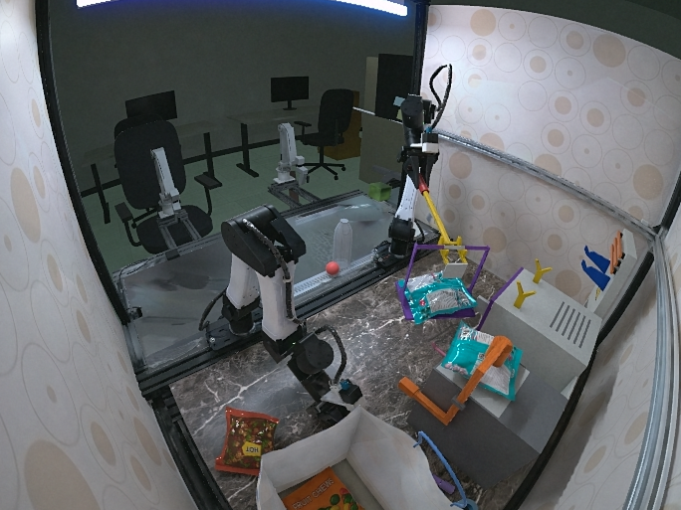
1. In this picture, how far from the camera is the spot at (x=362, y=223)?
The spot at (x=362, y=223) has a depth from the camera of 1342 millimetres.
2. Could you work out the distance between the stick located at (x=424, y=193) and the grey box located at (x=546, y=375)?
Taking depth into account, the stick located at (x=424, y=193) and the grey box located at (x=546, y=375) are 499 millimetres apart.
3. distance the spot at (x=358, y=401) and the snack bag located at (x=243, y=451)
The real-world distance between the spot at (x=358, y=401) and the snack bag located at (x=243, y=451) is approximately 244 millimetres.
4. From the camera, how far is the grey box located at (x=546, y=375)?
By my estimate, the grey box located at (x=546, y=375) is 535 millimetres from the camera.
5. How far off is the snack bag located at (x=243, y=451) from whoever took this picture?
The range from the camera to the snack bag located at (x=243, y=451) is 496 millimetres.
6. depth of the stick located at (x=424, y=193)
The distance from the camera to the stick located at (x=424, y=193) is 729 millimetres.
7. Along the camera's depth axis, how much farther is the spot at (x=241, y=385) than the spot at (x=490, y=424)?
The distance from the camera to the spot at (x=241, y=385) exceeds that to the spot at (x=490, y=424) by 248 millimetres.
